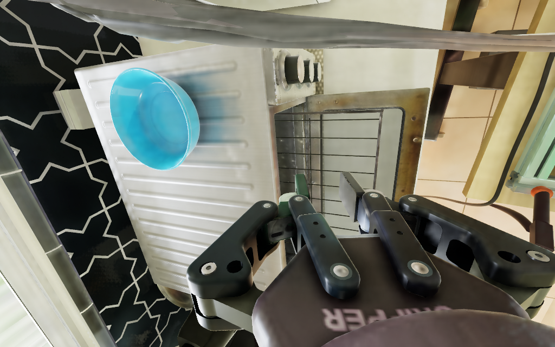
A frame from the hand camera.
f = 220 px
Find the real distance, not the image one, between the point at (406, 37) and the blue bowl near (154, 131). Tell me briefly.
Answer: Roughly 31.8 centimeters in a straight line.
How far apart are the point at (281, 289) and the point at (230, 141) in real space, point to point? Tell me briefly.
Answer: Roughly 22.1 centimeters in a straight line.
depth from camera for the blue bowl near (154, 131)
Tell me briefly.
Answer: Looks like 30.0 centimeters.
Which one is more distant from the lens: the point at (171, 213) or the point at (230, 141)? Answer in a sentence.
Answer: I'd go with the point at (171, 213).
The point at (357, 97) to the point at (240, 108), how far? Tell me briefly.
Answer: 22.1 centimeters or so.
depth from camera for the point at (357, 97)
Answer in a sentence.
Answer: Its depth is about 37.2 centimeters.
